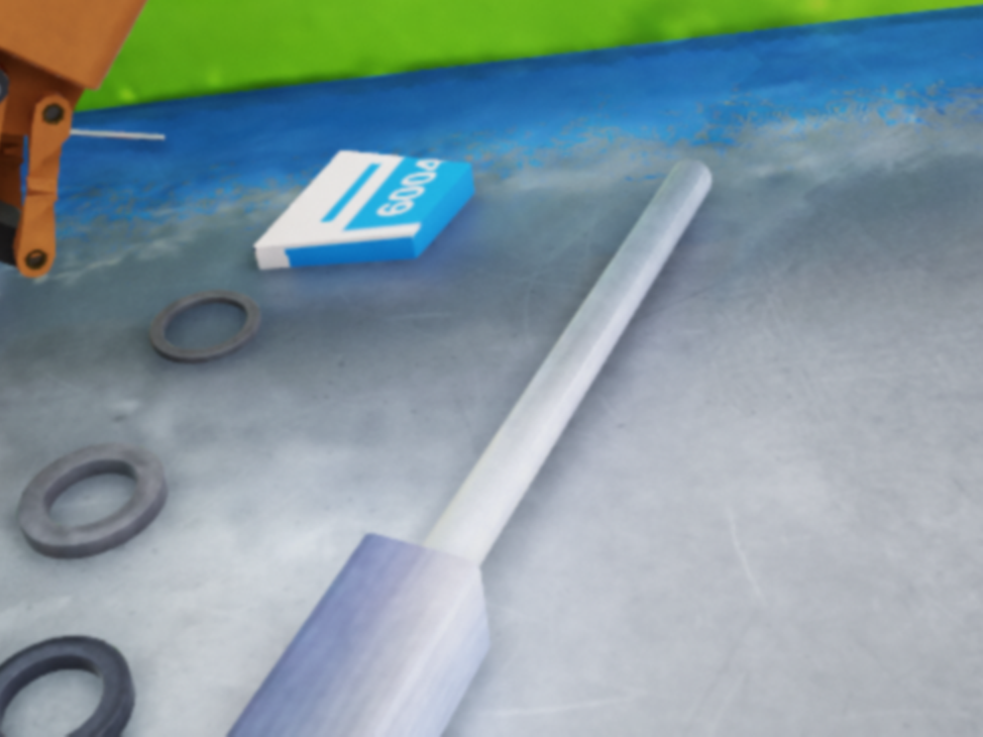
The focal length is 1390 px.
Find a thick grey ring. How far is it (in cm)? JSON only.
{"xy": [76, 543], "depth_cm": 40.0}
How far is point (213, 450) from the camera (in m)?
0.44
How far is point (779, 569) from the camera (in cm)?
37.9
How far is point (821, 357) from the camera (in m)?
0.45
